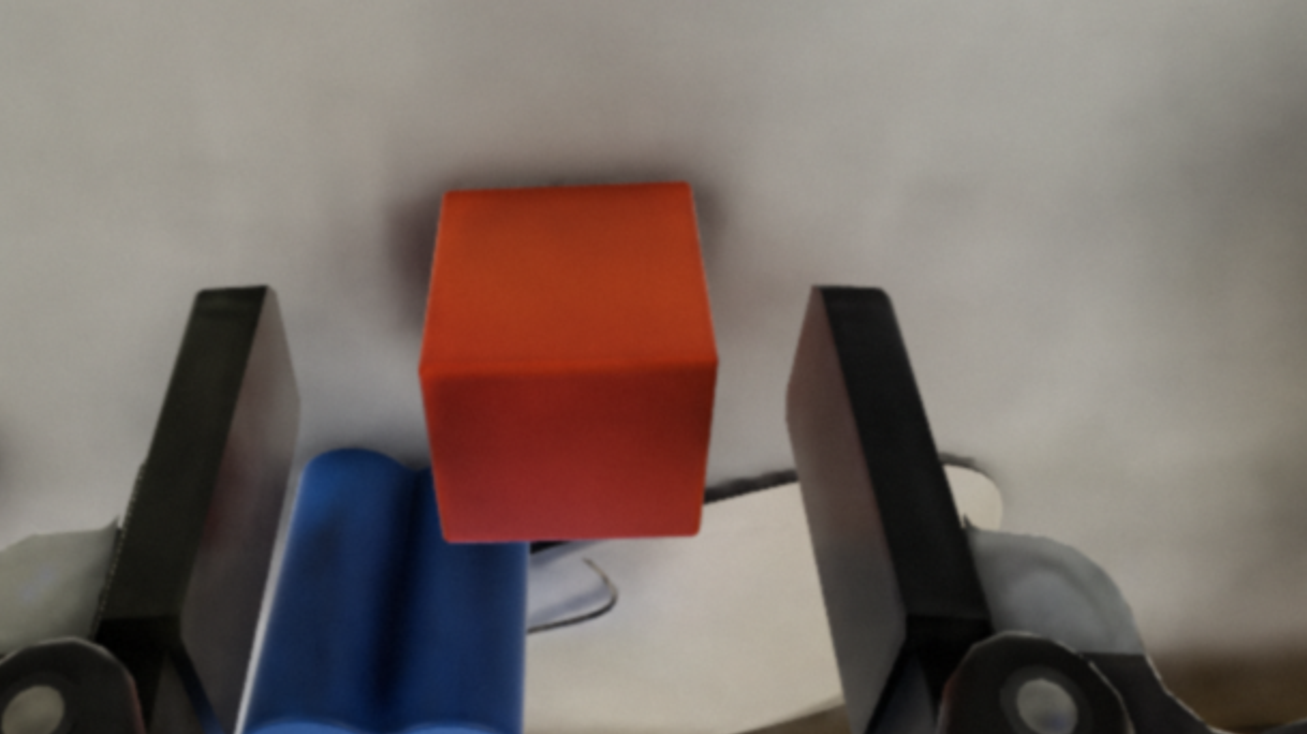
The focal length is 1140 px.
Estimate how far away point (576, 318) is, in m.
0.114
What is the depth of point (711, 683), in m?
0.202
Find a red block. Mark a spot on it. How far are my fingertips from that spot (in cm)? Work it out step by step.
Where the fingertips would meet: pixel (542, 317), depth ≈ 12.1 cm
Red block: pixel (569, 443), depth ≈ 11.6 cm
Ahead = object depth - fingertip depth = 11.6 - 12.1 = -0.5 cm
Right of the fingertips ≈ 0.3 cm
Down from the fingertips ≈ 1.2 cm
Straight-line distance = √(ahead² + right² + down²) = √((-0.5)² + 0.3² + 1.2²) = 1.3 cm
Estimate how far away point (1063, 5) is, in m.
0.116
